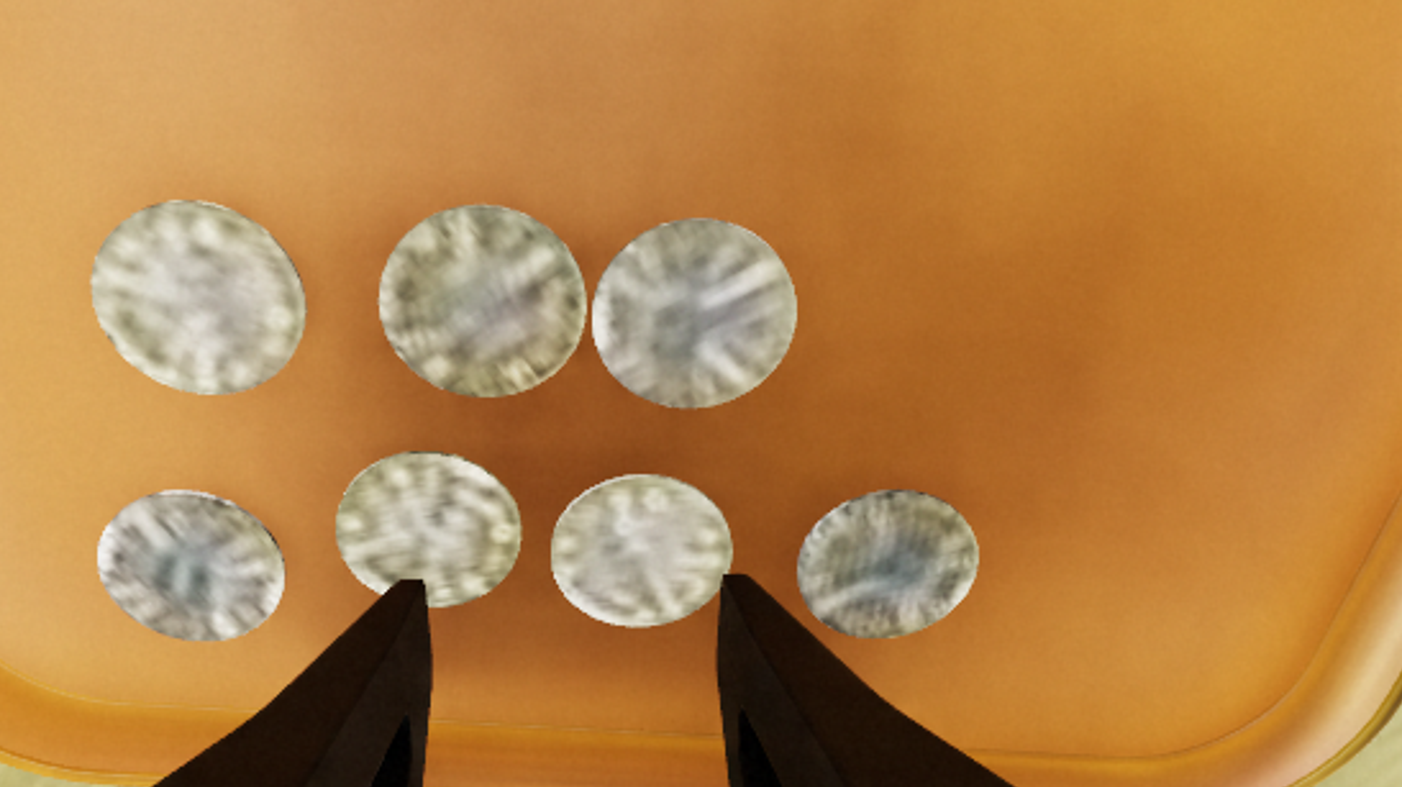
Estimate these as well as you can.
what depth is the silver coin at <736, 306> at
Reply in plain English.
Its depth is about 4.7 in.
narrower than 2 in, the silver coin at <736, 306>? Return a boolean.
True
